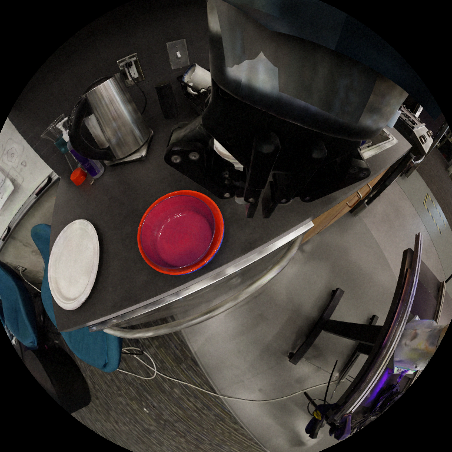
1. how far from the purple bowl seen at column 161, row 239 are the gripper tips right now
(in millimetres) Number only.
190
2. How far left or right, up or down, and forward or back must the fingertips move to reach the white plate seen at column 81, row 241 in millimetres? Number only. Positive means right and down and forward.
-386, 6, 145
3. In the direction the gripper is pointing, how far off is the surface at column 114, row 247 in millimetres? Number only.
138
